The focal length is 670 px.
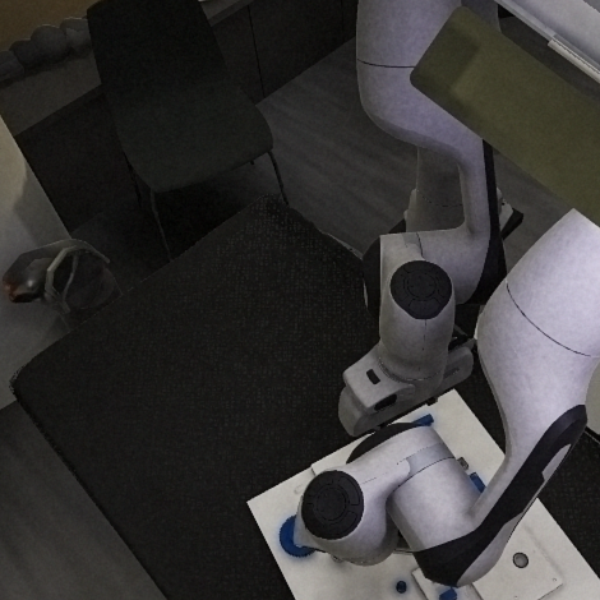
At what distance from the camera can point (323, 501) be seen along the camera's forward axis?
0.675 metres

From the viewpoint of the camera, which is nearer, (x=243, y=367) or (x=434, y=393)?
(x=434, y=393)

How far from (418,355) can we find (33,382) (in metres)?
0.744

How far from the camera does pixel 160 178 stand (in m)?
1.963

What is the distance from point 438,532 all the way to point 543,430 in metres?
0.165

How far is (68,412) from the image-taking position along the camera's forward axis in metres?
1.155

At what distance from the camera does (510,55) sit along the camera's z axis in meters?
0.326

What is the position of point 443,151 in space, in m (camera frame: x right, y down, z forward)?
(0.158, -0.162, 0.740)

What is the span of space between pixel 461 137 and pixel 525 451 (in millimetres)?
342

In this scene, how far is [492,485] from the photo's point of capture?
2.026 ft

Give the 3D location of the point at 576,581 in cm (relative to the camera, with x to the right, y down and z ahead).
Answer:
(38.5, 39.3, 89.6)

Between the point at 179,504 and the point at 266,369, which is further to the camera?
the point at 266,369

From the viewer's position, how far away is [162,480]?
41.83 inches

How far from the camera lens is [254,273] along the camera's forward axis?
1295 millimetres

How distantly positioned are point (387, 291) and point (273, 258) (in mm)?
589

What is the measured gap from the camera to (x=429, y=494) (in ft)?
2.212

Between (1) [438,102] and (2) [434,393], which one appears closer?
(1) [438,102]
